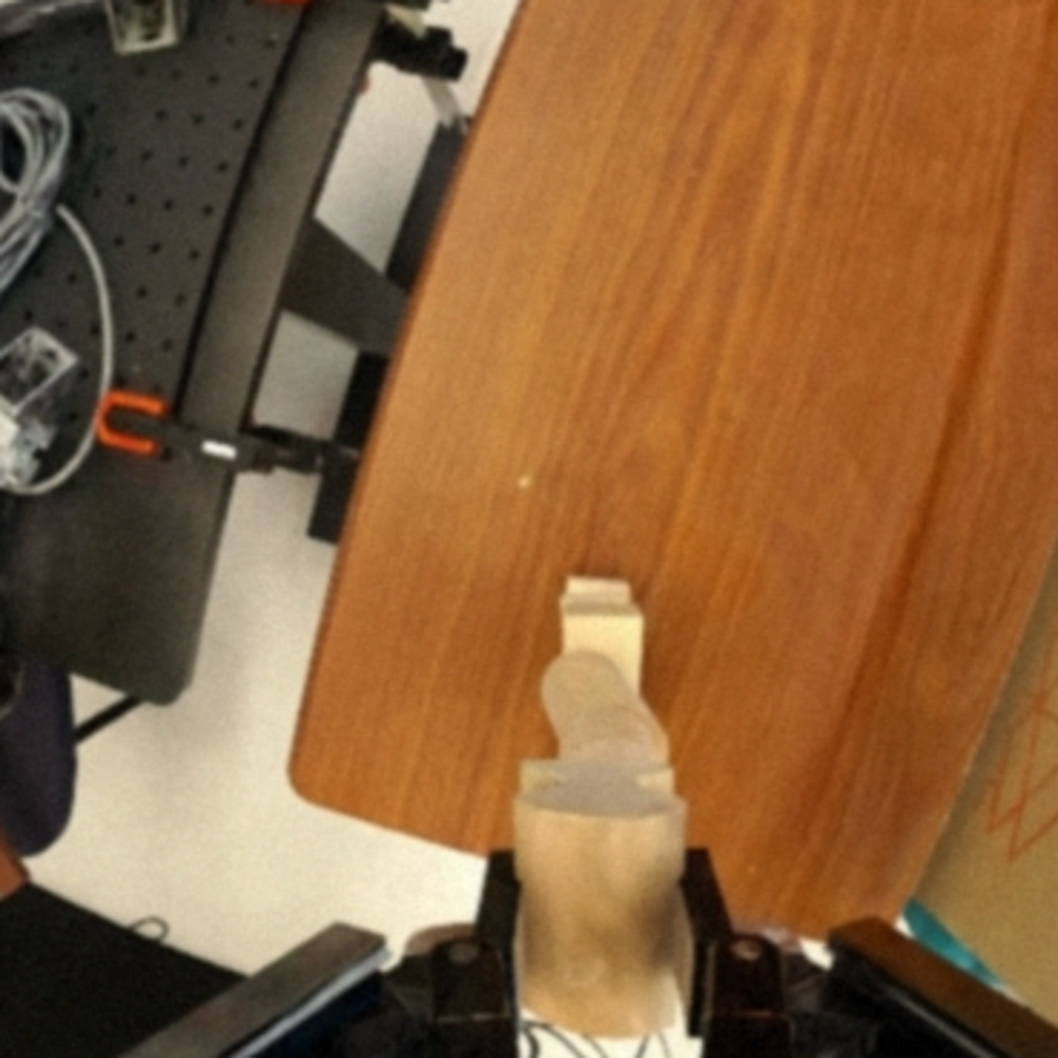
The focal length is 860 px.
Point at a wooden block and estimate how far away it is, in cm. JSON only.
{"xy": [572, 844], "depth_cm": 14.7}
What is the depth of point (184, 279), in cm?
39.7
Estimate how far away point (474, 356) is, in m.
0.377
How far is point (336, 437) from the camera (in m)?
1.078
